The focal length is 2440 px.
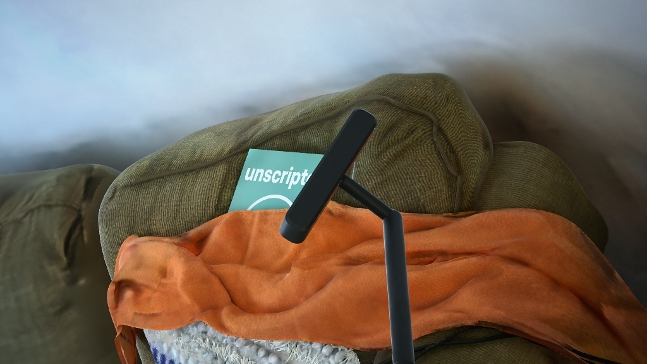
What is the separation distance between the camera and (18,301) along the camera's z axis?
367.2 centimetres

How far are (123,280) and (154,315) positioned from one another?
0.212ft

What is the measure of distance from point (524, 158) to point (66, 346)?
2.610 feet

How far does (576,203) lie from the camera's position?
3363mm

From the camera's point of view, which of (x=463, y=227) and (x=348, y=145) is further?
(x=463, y=227)

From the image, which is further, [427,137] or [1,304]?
[1,304]

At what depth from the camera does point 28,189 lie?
3726 millimetres

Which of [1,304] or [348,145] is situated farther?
[1,304]

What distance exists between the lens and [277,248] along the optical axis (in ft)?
10.90

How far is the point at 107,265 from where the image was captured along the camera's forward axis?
3578 millimetres

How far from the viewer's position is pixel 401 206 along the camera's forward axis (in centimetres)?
328.7

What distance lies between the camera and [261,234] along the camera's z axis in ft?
11.00

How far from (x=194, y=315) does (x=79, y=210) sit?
1.449 feet

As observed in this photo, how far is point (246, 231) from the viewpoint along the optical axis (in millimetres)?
3375

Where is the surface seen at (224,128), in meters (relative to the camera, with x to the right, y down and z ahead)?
(-0.146, -0.079, 3.606)

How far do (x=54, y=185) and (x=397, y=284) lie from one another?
4.188 feet

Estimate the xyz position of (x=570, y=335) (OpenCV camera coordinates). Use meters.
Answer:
(0.327, 0.203, 3.227)

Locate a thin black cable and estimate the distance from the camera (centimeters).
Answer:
[457,332], 315.6 centimeters
